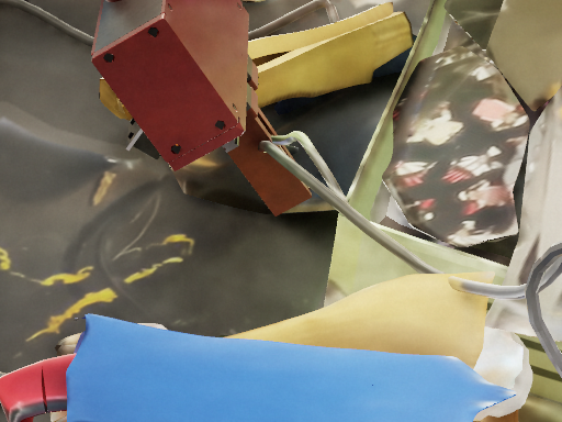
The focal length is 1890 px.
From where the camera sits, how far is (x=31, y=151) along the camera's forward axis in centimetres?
111.3

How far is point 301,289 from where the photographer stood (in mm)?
1053

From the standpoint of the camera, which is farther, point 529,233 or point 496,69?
point 496,69

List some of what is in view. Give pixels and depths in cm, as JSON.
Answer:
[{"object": "black floral cloth", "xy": [470, 121], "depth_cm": 99.5}]

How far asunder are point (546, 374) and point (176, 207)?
24.9 centimetres

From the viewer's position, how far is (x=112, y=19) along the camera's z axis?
93.8cm

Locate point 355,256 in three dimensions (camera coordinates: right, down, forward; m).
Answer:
(0.037, 0.023, 0.952)

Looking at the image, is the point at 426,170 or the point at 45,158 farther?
the point at 45,158

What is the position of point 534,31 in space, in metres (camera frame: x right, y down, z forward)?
(0.136, -0.097, 1.018)

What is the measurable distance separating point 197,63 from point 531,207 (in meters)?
0.18

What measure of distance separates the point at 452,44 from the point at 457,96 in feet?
0.17

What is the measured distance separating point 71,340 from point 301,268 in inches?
5.52

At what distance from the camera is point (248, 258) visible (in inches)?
41.99

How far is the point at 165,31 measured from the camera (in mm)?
903

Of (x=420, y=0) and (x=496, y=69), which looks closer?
(x=496, y=69)

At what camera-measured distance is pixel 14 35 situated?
118.1 cm

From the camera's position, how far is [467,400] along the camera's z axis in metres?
0.81

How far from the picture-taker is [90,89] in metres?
1.15
